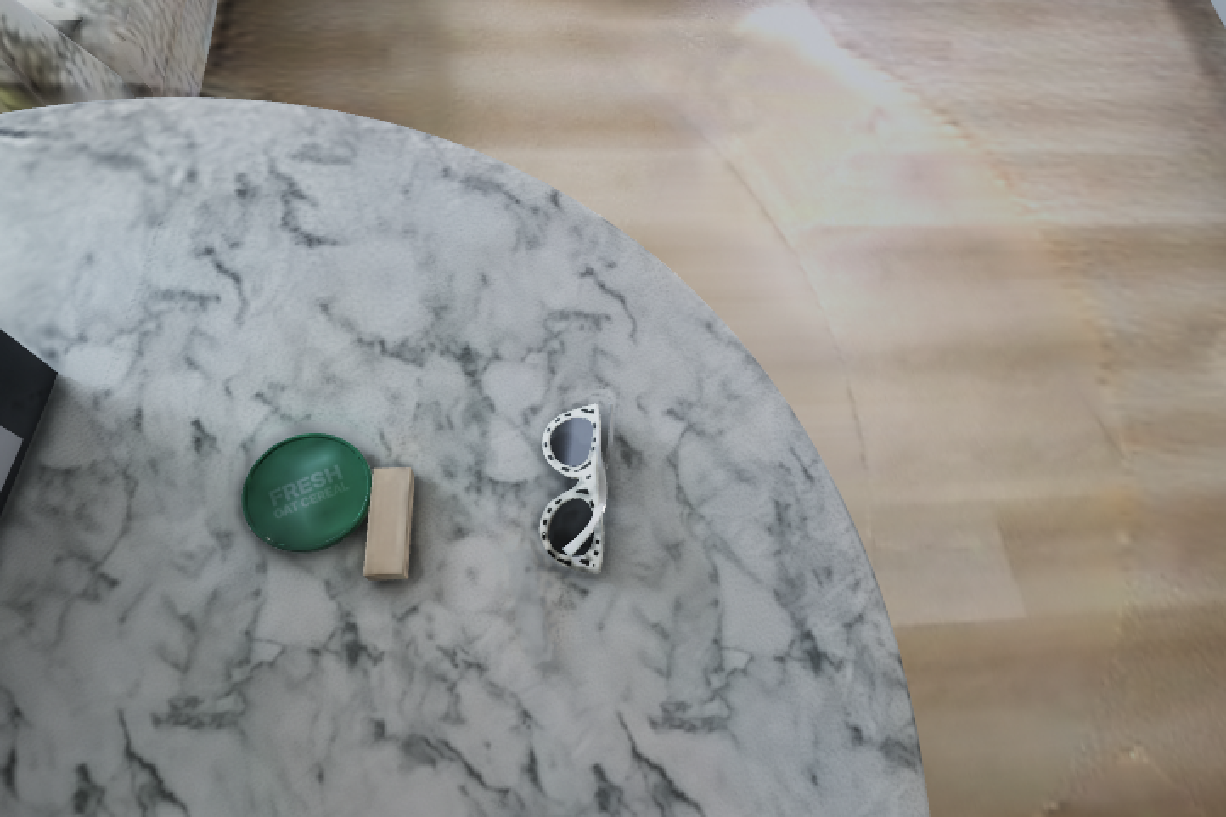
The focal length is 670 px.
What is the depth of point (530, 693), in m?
0.426
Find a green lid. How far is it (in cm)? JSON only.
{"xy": [335, 478], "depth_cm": 46.3}
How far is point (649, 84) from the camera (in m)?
1.687
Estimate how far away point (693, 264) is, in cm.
148.9
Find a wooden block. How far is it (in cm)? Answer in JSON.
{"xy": [388, 537], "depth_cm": 43.9}
